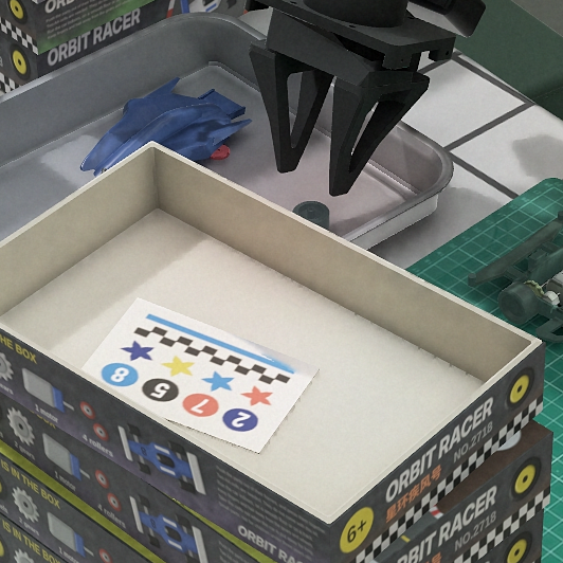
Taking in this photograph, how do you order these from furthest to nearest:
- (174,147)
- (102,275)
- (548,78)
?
(548,78) > (174,147) > (102,275)

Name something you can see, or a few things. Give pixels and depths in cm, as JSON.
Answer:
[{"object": "sticker sheet", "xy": [239, 410], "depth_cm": 102.5}, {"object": "blue body shell", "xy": [180, 121], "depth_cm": 141.2}]

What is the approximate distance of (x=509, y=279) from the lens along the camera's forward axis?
1306mm

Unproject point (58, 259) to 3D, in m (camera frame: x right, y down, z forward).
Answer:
(-0.103, -0.010, 1.096)

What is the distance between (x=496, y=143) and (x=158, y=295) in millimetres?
383

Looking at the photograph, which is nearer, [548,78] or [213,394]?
[213,394]

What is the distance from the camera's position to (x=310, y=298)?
108.3 cm

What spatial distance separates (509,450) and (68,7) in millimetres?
514

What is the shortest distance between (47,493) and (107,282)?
104mm

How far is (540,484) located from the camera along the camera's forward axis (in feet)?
3.37

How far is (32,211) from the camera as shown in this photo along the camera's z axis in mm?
1365

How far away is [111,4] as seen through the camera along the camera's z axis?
1428mm

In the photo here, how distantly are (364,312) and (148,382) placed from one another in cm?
10.4

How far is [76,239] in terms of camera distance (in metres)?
1.10

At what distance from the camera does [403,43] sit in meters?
1.25

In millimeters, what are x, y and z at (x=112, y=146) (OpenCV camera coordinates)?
(-100, -80, 1405)

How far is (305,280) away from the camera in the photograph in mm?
1087

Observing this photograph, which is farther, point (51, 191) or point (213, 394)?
point (51, 191)
